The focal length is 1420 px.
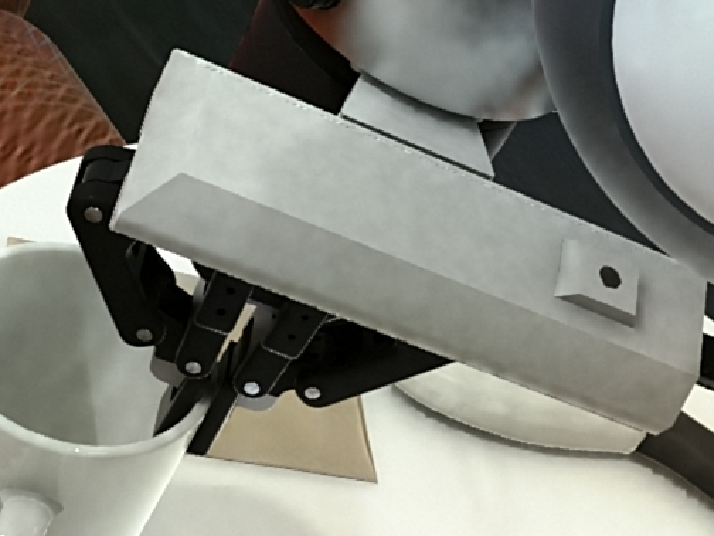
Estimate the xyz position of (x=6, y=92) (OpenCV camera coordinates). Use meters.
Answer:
(-0.287, -0.143, 1.162)

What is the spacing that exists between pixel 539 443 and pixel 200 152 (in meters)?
0.436

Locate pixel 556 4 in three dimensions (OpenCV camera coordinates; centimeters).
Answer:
(3.1, -4.1, 22.2)

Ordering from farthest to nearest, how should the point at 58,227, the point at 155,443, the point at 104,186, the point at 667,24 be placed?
the point at 58,227, the point at 155,443, the point at 104,186, the point at 667,24

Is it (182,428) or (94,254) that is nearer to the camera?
(94,254)

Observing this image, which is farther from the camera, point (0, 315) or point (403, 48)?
point (0, 315)

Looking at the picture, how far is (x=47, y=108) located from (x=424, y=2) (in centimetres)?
90.0

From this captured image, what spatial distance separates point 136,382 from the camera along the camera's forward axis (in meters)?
0.508

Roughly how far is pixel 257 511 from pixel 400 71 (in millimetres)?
311

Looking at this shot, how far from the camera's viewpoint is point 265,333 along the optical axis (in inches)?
16.86

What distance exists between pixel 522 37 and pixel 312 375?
0.155m

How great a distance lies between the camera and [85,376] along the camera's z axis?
518 mm

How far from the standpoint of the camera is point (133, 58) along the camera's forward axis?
2035mm

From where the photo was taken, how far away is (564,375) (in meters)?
0.311

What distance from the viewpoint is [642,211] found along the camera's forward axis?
22.7 cm

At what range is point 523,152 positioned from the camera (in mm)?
2299

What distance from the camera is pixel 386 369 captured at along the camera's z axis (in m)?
0.436
